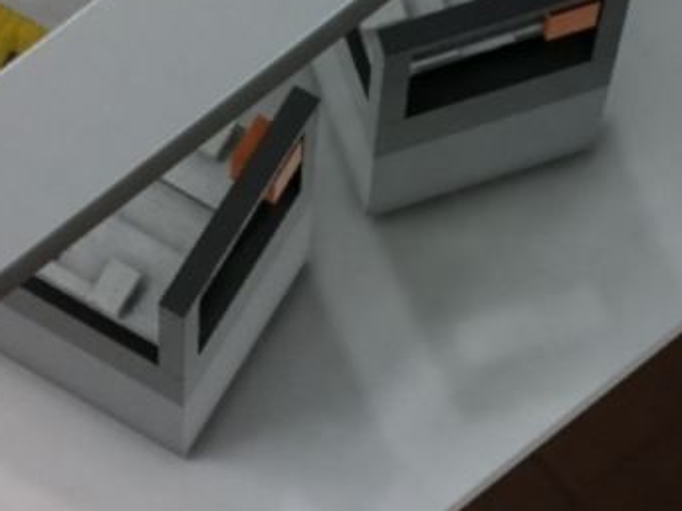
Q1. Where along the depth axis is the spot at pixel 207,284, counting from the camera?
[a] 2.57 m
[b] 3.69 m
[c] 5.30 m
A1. a

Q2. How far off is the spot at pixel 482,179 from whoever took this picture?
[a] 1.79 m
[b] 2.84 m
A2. b

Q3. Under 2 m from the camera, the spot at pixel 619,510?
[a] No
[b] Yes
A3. a

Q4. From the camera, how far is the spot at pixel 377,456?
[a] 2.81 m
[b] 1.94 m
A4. a

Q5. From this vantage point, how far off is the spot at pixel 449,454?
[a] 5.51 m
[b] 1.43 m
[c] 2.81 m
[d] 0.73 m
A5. c

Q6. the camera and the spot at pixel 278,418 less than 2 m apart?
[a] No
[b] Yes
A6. a

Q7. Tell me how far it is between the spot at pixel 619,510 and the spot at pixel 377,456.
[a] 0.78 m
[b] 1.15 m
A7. a

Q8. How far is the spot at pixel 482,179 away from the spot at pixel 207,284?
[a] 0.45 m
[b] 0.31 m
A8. b

